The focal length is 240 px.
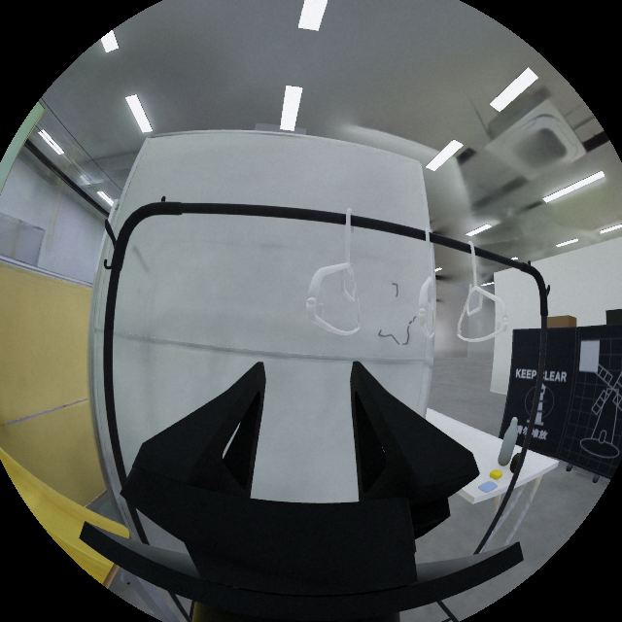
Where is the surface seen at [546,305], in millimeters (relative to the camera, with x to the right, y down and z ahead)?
(639, -14, 417)

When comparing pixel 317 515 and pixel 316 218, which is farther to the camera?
pixel 316 218

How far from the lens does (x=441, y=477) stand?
0.126 ft

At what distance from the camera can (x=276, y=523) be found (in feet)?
0.116

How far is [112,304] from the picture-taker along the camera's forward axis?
30.3 cm

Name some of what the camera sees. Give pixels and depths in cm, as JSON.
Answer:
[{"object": "white plastic clothes hanger", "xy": [311, 312], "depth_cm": 16.9}, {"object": "black clothes rack", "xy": [251, 209], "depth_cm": 34.4}]

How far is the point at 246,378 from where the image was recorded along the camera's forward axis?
95 millimetres

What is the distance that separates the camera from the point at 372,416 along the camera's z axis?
7.5 cm

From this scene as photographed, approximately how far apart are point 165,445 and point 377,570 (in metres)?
0.059

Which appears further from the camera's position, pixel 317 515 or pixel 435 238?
pixel 435 238

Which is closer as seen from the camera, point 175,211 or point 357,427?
point 357,427

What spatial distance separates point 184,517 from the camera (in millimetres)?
33

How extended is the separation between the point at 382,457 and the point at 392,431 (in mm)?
43

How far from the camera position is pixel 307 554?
0.029 meters

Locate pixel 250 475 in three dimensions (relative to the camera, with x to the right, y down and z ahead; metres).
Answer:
(-0.027, 0.074, 0.087)

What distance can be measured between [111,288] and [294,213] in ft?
1.108

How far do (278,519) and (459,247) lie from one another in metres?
0.495

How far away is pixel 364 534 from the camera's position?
0.032 metres
